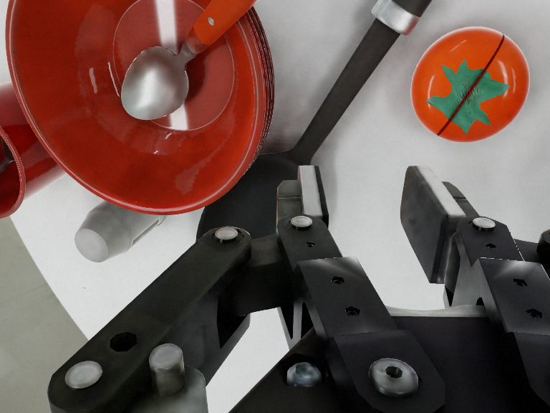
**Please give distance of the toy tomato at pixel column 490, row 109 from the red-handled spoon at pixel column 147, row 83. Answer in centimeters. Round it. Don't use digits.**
twenty-one centimetres

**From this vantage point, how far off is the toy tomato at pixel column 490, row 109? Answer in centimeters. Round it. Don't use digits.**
twenty-six centimetres

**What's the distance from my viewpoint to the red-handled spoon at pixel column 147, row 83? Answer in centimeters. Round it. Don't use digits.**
thirty-three centimetres

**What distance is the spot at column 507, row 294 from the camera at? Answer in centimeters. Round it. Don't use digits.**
nine centimetres

